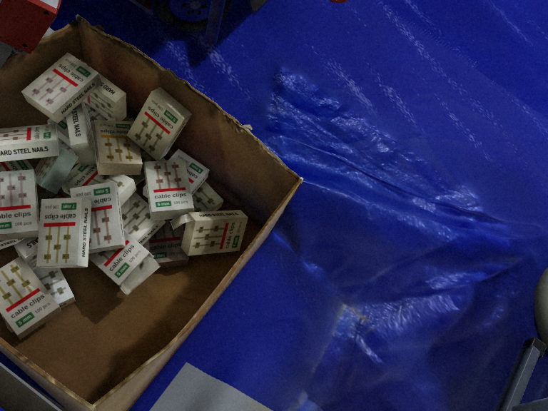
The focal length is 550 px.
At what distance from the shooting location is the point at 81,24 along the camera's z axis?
2.621 feet

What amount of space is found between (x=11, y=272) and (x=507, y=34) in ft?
3.86

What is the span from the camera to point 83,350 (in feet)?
2.52

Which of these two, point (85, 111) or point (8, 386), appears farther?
point (85, 111)

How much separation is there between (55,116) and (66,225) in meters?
0.16

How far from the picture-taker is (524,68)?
125.7 cm

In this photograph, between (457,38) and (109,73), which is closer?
(109,73)

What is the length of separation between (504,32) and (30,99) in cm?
106.6

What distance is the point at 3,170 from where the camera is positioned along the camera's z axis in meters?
0.79

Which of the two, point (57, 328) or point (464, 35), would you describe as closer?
point (57, 328)

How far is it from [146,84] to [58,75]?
126mm

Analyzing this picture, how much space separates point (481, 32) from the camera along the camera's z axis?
1281 mm

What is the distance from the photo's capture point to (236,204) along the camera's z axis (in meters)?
0.92

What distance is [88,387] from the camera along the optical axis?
0.75m

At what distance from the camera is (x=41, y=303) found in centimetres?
73.3

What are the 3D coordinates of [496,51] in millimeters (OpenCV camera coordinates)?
(513, -354, 1258)

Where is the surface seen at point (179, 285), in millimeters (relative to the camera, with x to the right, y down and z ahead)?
(-145, 123, 840)
